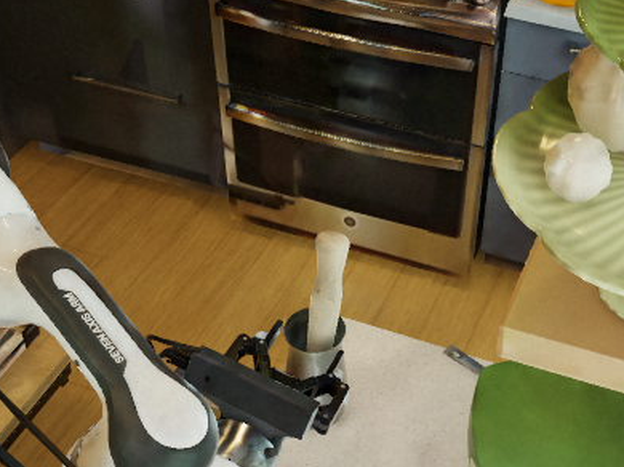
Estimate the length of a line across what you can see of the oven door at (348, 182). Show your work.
True size ≈ 74.5 cm
Opposite edges: (224, 154), (478, 213)
Apparent size = √((478 − 224)² + (213 − 154)²) = 261 px
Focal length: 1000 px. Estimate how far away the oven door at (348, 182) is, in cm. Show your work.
Depth = focal length × true size / apparent size = 1000 × 74.5 / 261 = 285.4 cm
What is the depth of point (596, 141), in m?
0.72
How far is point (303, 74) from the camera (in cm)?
256.7
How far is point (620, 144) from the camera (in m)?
0.76
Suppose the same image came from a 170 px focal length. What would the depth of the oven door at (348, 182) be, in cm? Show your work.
Depth = focal length × true size / apparent size = 170 × 74.5 / 261 = 48.5 cm
